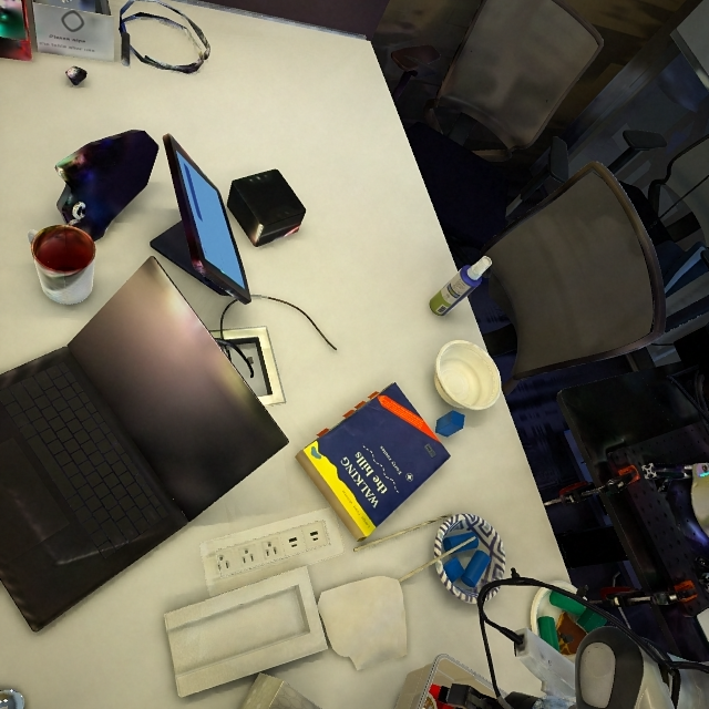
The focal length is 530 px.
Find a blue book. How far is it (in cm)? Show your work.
Pixel: (371, 480)
Edges: (343, 418), (405, 500)
Span in pixels = √((405 − 343)² + (500 − 418)²) = 103 px
True span ≈ 17.9 cm
Depth = focal length × true span / span in pixels = 530 × 17.9 / 103 = 92.1 cm
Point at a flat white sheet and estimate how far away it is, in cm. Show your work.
Pixel: (368, 625)
Edges: (327, 635), (404, 610)
Span in pixels = √((404 − 327)² + (635 − 610)²) = 81 px
True span ≈ 13.5 cm
Depth = focal length × true span / span in pixels = 530 × 13.5 / 81 = 88.3 cm
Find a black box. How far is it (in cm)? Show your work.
Pixel: (255, 204)
Edges: (245, 177), (285, 235)
Span in pixels = √((285 − 245)² + (235 − 177)²) = 70 px
True span ≈ 13.9 cm
Depth = focal length × true span / span in pixels = 530 × 13.9 / 70 = 105.2 cm
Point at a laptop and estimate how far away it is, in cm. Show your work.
Pixel: (152, 420)
Edges: (32, 360), (164, 540)
Span in pixels = √((164 − 32)² + (540 − 360)²) = 223 px
True span ≈ 34.4 cm
Depth = focal length × true span / span in pixels = 530 × 34.4 / 223 = 81.8 cm
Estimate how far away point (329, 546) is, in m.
0.90
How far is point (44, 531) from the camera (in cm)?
73.7
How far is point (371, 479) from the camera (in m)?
0.93
